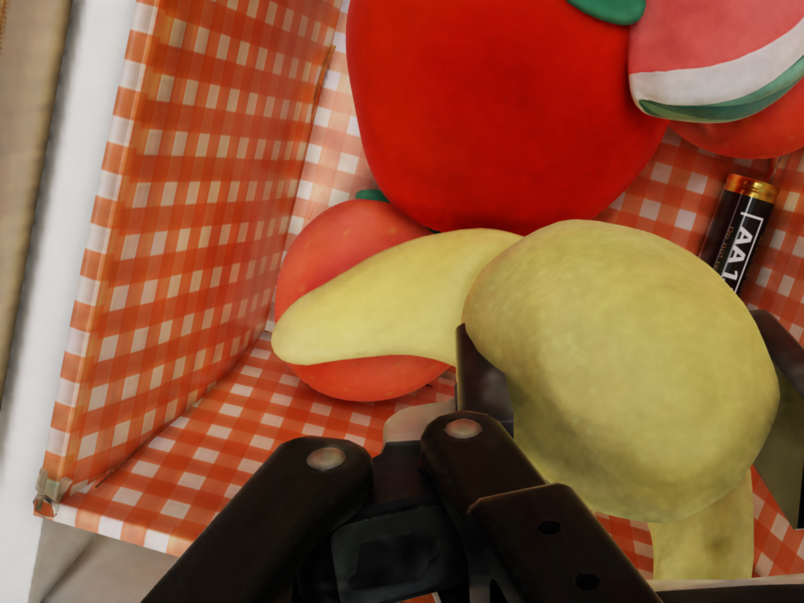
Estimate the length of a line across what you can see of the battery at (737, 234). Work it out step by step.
Physical size ≈ 1.4 cm
Edges: (710, 224), (760, 243)
Size in the image = sqrt((760 - 710)^2 + (243 - 224)^2) = 53 px
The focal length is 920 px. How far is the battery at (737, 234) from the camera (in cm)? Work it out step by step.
Depth = focal length * physical size / size in the image = 920 * 1.4 / 53 = 24.3 cm
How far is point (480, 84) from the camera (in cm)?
18.5
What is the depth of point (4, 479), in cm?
19.1
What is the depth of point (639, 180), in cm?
26.0
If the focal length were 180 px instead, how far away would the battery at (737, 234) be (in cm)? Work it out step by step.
Depth = focal length * physical size / size in the image = 180 * 1.4 / 53 = 4.8 cm
